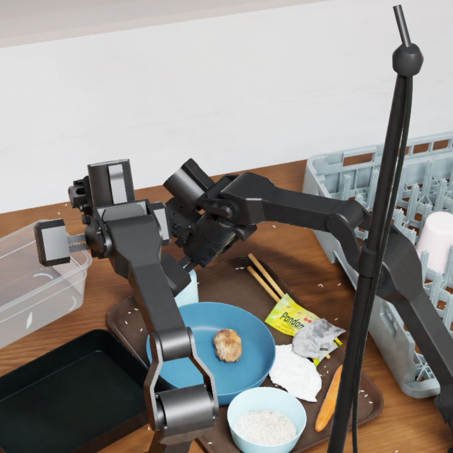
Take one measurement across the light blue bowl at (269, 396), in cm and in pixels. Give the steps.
True span ≈ 11.7 cm
Opposite edges: (228, 423), (306, 423)
Span in pixels = 306 - 228 = 78 px
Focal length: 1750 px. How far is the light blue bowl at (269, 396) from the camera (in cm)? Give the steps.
Depth = focal length × true span / span in pixels = 1750 × 11.7 / 78 = 262.5 cm
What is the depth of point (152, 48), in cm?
285.5
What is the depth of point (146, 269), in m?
2.224
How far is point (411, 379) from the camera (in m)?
2.749
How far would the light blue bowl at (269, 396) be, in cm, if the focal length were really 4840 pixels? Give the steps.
Depth = focal length × true span / span in pixels = 4840 × 11.7 / 78 = 726.0 cm
